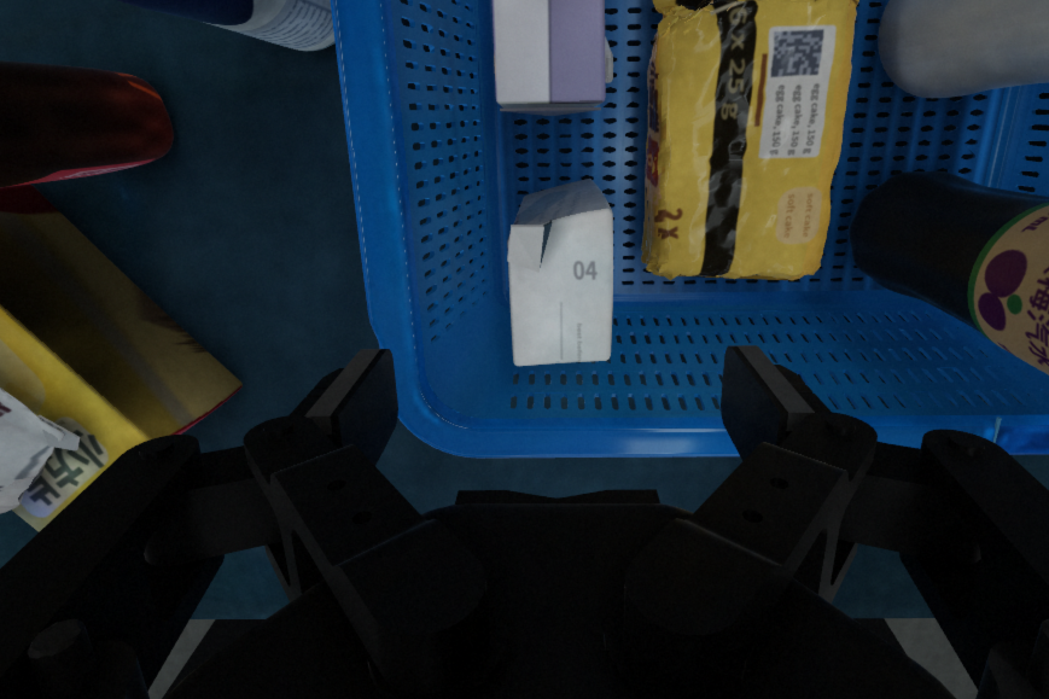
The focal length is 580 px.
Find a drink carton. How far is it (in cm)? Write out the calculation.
Pixel: (560, 44)
Endpoints: (492, 15), (604, 10)
Size in the image = √((604 − 492)² + (15 − 10)²) = 112 px
Physical size ≈ 4.1 cm
Depth = focal length × physical size ÷ size in the image = 580 × 4.1 ÷ 112 = 21.2 cm
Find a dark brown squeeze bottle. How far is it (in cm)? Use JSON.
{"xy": [21, 104], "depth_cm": 22.5}
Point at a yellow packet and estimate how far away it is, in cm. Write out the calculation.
Pixel: (730, 161)
Endpoints: (647, 110), (844, 116)
Size in the image = √((844 − 647)² + (116 − 110)²) = 197 px
Physical size ≈ 8.8 cm
Depth = focal length × physical size ÷ size in the image = 580 × 8.8 ÷ 197 = 25.9 cm
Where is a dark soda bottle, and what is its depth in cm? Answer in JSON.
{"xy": [990, 257], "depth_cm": 21.2}
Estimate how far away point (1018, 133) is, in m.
0.301
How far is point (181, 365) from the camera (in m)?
0.334
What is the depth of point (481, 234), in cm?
31.0
